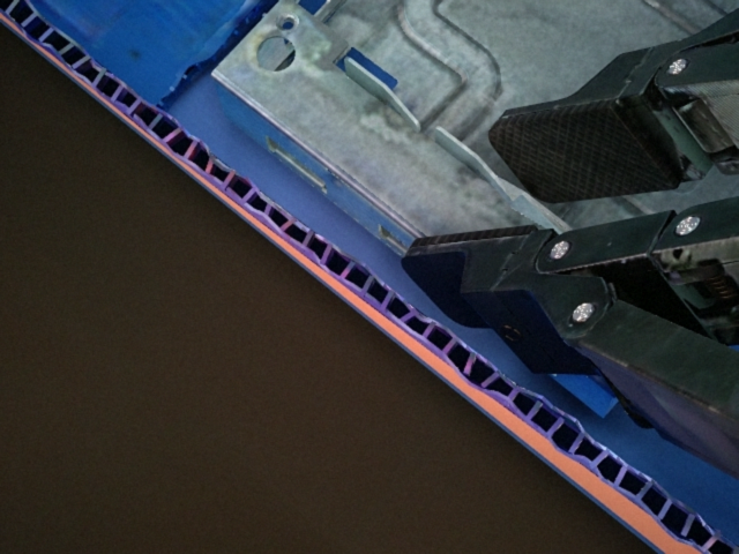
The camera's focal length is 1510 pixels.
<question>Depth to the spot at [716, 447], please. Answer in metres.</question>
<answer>0.21</answer>
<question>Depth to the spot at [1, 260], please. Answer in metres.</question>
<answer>0.36</answer>
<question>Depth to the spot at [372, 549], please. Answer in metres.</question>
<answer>0.33</answer>
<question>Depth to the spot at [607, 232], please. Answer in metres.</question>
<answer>0.25</answer>
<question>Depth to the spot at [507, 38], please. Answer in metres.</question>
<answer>0.35</answer>
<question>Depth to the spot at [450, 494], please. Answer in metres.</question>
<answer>0.33</answer>
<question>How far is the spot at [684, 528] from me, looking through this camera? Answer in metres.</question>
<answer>0.22</answer>
